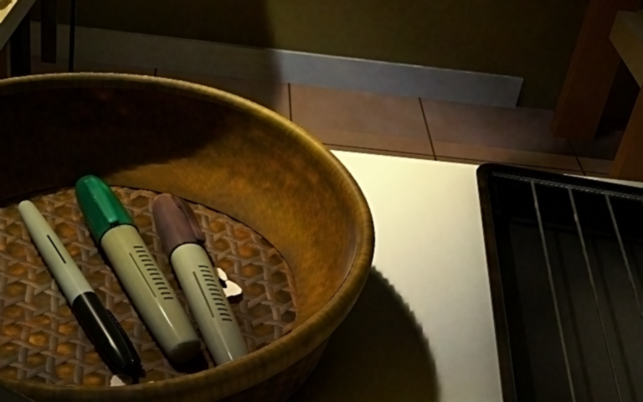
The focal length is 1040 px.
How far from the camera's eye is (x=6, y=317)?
0.48 meters

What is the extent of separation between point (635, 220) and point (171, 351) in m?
0.31

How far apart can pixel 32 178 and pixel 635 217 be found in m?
0.35

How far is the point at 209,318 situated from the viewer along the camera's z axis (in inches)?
18.46

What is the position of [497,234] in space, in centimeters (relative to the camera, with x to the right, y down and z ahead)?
(10.3, 2.0, 60.5)

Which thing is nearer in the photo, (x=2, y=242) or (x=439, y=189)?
(x=2, y=242)

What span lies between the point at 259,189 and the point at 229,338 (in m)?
0.13

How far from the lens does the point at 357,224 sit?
49.5 centimetres

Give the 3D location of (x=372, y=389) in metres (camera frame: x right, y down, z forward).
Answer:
(0.024, 0.089, 0.486)

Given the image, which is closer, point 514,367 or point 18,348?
point 18,348

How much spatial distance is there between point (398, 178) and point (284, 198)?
10.4 centimetres

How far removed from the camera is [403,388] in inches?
19.31

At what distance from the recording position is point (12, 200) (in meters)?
0.56

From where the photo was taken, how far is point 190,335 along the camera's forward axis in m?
0.47

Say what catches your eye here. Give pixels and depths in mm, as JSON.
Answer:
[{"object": "purple capped marker", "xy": [196, 267], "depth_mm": 496}, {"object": "wire rack", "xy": [543, 182], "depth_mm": 611}, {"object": "green capped marker", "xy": [167, 316], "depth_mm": 474}, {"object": "slim marker", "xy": [45, 237], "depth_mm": 516}]

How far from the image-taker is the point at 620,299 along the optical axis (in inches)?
22.51

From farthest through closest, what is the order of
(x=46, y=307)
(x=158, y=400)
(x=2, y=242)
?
(x=2, y=242) > (x=46, y=307) > (x=158, y=400)

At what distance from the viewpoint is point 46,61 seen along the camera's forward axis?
48.09 inches
